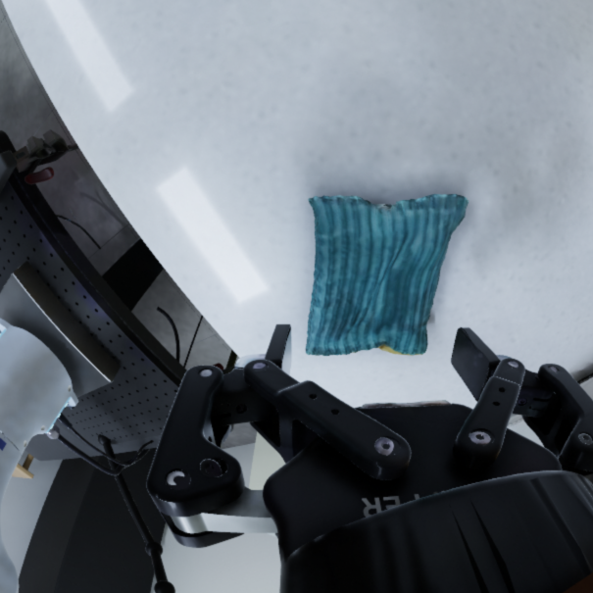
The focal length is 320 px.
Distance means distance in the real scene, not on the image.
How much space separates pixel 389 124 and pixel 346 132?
0.023 meters

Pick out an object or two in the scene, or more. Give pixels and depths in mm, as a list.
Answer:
- teal sponge (355, 308): 187 mm

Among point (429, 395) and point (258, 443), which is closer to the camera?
point (429, 395)

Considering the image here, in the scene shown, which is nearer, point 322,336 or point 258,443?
point 322,336

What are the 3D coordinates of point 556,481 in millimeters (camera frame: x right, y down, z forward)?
(40, 29, 33)

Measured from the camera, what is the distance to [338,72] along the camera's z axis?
13.1 centimetres

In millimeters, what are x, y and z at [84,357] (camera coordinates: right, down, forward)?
(-310, 86, 398)

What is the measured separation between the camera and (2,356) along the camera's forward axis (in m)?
0.314

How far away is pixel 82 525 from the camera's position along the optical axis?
115.7 centimetres

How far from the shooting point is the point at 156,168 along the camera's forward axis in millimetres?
165

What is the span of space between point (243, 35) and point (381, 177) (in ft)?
0.344

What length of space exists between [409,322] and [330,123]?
121mm

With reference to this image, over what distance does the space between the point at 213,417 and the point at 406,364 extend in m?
0.171

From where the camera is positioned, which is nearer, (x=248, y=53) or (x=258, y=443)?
(x=248, y=53)

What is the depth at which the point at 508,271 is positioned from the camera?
0.183m

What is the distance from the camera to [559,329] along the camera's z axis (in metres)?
0.207

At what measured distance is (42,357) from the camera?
354mm

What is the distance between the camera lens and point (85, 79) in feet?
0.435
